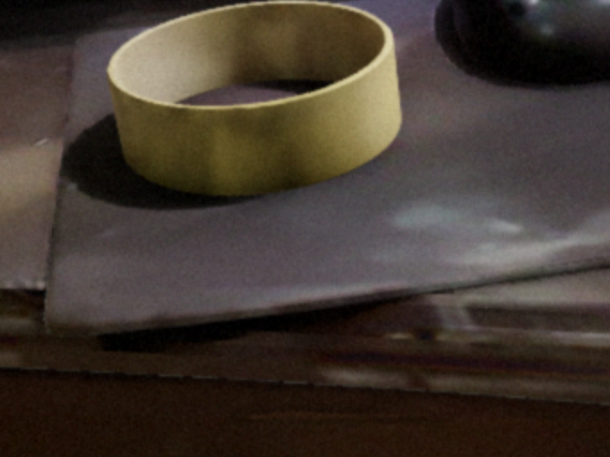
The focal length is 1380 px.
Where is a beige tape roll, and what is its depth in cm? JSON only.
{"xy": [228, 51], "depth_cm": 44.0}
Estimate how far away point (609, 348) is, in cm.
31.1
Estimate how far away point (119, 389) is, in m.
0.35
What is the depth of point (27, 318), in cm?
35.6
